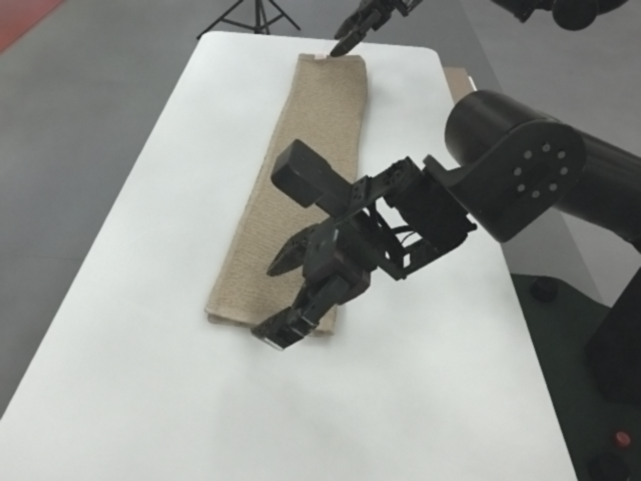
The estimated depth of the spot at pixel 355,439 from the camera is 21 inches.
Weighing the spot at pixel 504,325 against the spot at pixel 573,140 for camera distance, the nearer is the spot at pixel 573,140.
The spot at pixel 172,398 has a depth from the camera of 22 inches.
